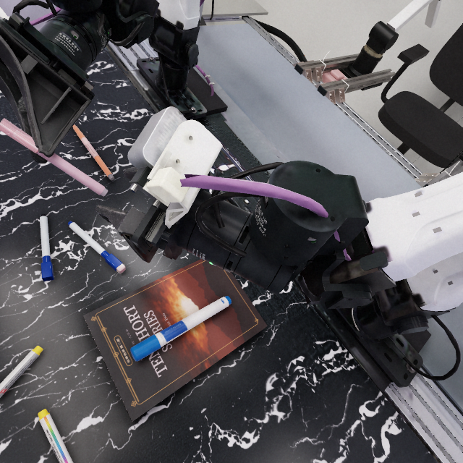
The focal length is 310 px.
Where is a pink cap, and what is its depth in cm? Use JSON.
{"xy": [29, 143], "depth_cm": 31.5}
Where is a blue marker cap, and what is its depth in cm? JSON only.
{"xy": [120, 268], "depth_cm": 44.0}
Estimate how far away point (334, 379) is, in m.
0.46
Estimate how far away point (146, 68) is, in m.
0.69
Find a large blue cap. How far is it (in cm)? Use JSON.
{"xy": [148, 347], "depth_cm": 36.7}
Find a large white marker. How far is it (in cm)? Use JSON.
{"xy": [179, 326], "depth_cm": 39.1}
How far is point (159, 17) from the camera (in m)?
0.54
